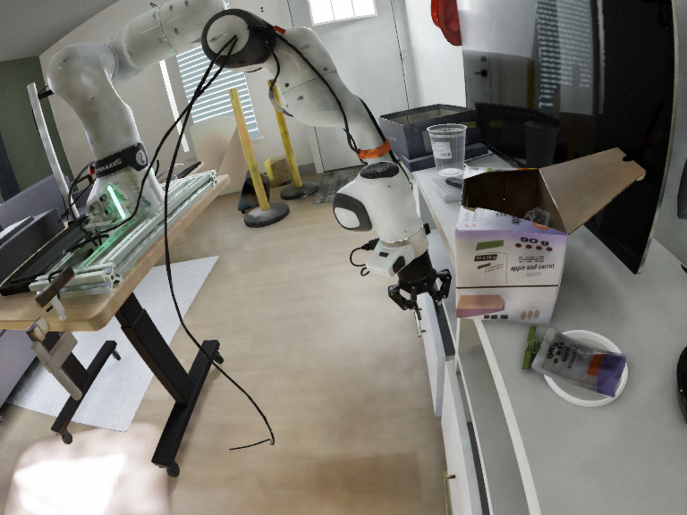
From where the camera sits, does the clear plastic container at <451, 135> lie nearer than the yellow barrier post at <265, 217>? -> Yep
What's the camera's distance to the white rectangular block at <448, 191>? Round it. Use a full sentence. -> From where the picture was taken, the white rectangular block at <448, 191> is about 77 cm away.
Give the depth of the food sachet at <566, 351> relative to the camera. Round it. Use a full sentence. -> The depth at the food sachet at <566, 351> is 32 cm.
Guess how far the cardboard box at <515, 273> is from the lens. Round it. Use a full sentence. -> The picture puts the cardboard box at <515, 273> at a depth of 37 cm.
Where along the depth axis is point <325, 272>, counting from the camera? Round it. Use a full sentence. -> The camera sees point <325, 272> at a depth of 170 cm.
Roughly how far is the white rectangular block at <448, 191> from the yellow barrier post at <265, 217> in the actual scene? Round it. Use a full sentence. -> The straight-line distance between the white rectangular block at <448, 191> and the yellow barrier post at <265, 217> is 182 cm.
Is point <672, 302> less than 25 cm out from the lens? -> Nope
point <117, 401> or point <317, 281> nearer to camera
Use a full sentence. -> Between point <117, 401> and point <317, 281>, the one that comes first in depth is point <117, 401>.
